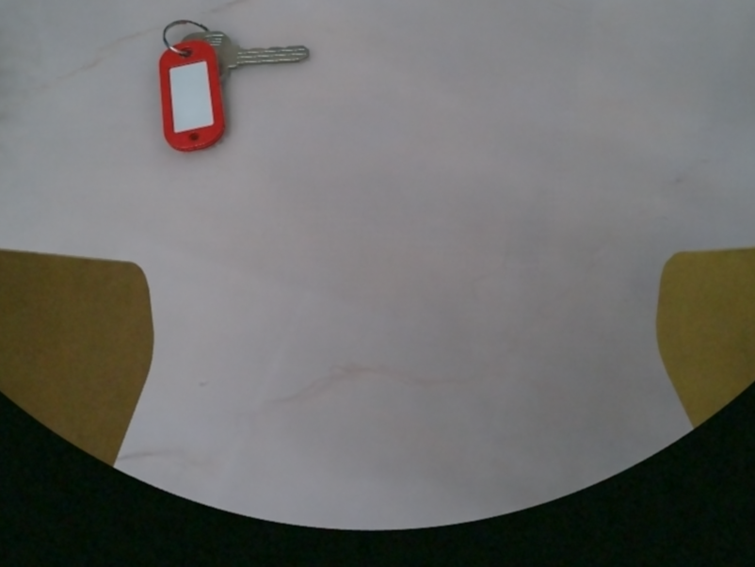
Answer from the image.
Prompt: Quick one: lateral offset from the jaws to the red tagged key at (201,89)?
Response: Left 6.8 cm.

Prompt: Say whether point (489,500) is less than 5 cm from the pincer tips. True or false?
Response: False.

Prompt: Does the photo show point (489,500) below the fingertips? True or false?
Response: True.

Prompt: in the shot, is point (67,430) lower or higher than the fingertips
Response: Lower.

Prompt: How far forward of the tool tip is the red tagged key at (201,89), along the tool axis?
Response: Around 16.1 cm.

